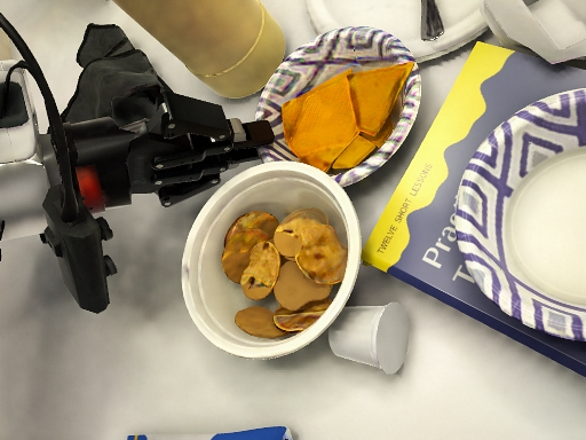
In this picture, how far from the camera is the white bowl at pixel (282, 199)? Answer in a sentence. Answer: The depth is 0.505 metres.
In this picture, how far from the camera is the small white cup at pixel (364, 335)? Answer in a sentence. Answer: The depth is 0.413 metres.
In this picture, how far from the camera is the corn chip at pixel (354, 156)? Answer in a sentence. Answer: The depth is 0.492 metres.
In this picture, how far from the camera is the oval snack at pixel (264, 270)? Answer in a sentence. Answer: The depth is 0.492 metres.
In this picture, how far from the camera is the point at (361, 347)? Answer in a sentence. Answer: The depth is 0.415 metres.
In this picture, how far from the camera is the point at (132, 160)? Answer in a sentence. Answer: The depth is 0.466 metres.
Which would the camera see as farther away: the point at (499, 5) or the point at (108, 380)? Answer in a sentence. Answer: My answer is the point at (108, 380).
